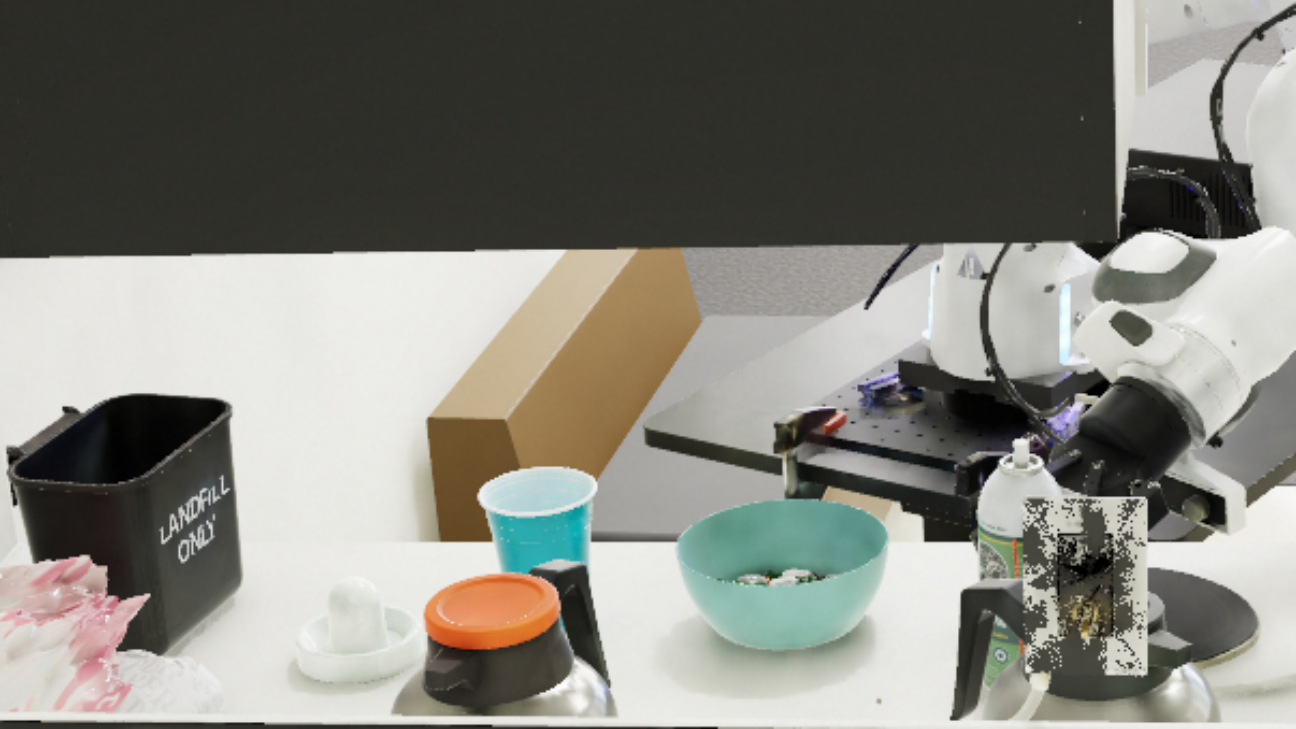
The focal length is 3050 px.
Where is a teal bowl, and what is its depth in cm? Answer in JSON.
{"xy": [787, 624], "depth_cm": 236.4}
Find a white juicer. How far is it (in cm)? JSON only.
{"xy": [364, 629], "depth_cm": 240.1}
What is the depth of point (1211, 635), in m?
2.350
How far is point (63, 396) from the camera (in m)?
2.828
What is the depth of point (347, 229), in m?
1.840
